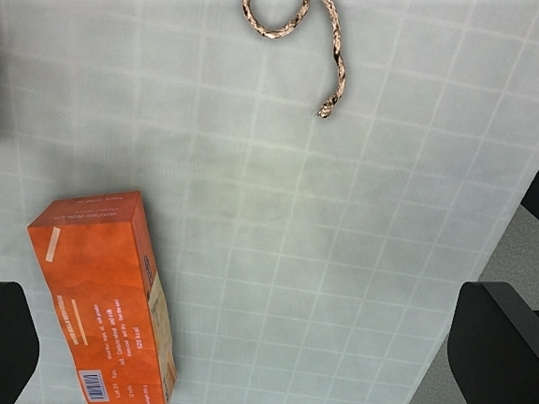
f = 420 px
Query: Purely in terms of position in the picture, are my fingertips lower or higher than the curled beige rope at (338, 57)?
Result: In the picture, the fingertips appear lower than the curled beige rope at (338, 57).
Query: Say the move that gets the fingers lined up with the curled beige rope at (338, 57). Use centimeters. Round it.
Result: Adjust 6 centimeters right and 2 centimeters up.
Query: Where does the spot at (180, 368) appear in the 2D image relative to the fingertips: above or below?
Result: In the 2D image, the spot at (180, 368) is below the fingertips.
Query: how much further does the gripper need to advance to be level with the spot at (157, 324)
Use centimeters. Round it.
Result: About 24 centimeters.
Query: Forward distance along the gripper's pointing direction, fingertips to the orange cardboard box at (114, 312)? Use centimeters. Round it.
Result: 22 centimeters.
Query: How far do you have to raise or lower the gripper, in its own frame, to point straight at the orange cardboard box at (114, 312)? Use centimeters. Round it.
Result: Should be 19 centimeters down.
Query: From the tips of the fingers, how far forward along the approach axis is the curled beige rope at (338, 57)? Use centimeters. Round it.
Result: 25 centimeters or so.
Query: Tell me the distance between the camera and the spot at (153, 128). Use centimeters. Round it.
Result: It's roughly 34 centimeters from the lens.
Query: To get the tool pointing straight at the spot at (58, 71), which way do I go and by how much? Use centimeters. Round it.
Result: Move the gripper 15 centimeters left and 1 centimeter up.
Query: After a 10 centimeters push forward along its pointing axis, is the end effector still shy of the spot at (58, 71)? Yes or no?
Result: Yes.
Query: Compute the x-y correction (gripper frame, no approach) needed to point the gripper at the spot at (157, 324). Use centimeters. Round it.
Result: To center the spot at (157, 324) on the tool axis, the gripper moves 10 centimeters left and 22 centimeters down.
